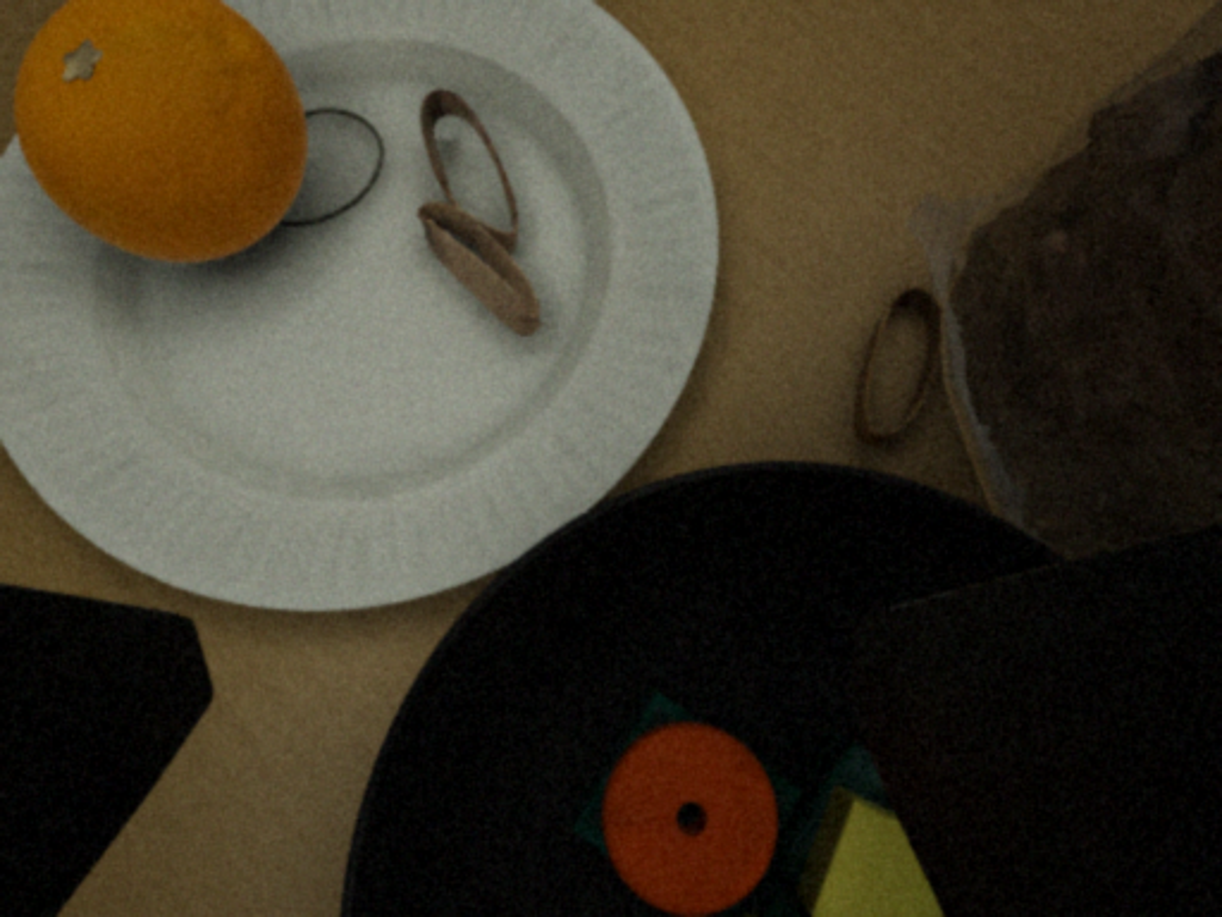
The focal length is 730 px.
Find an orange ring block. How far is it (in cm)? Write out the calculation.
Position in the image: (698, 884)
Edges: (601, 819), (777, 819)
Size in pixels = 777 - 601 = 176 px
Real size: about 3.8 cm
Depth = focal length * real size / size in pixels = 730 * 3.8 / 176 = 15.8 cm
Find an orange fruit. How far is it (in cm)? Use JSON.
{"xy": [113, 91], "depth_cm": 18.4}
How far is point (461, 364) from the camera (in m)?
0.233
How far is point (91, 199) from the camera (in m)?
0.194
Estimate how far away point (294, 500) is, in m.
0.212
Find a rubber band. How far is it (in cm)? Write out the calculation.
Position in the image: (867, 438)
Edges: (864, 356), (932, 379)
Size in pixels = sqrt((932 - 864)^2 + (379 - 356)^2) = 72 px
Real size: about 2.1 cm
Depth = focal length * real size / size in pixels = 730 * 2.1 / 72 = 21.3 cm
